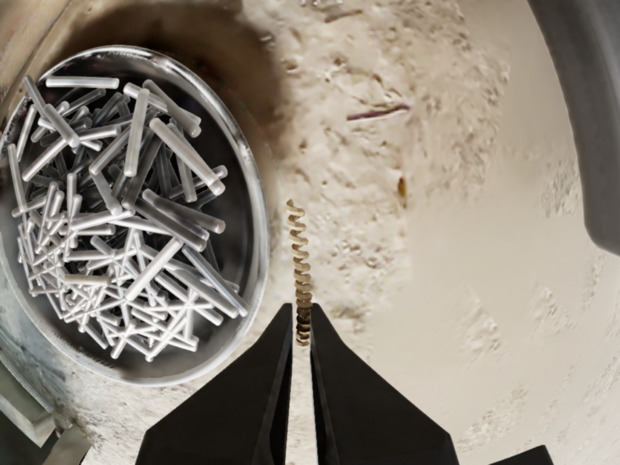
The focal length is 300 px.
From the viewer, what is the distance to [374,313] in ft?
0.724

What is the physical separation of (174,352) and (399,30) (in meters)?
0.300

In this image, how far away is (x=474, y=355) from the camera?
0.781ft

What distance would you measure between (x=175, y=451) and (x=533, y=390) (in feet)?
1.331

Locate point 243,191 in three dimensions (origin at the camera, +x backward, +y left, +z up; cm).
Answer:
(-19.1, 4.3, 2.7)

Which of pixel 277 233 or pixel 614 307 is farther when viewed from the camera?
pixel 614 307

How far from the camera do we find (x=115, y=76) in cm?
16.6

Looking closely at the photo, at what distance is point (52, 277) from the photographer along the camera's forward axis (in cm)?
17.9

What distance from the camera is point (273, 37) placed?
169 millimetres

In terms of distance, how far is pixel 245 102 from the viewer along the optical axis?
0.591 ft

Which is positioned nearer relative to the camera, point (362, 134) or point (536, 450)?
point (536, 450)

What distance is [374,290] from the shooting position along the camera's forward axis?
21.6cm

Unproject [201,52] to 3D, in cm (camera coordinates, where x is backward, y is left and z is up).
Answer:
(-17.0, 7.3, 12.1)

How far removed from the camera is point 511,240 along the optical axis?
0.691ft

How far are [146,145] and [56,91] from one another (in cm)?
11.5

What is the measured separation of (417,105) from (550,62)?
5.90 inches

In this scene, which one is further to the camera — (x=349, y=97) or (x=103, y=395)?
(x=103, y=395)
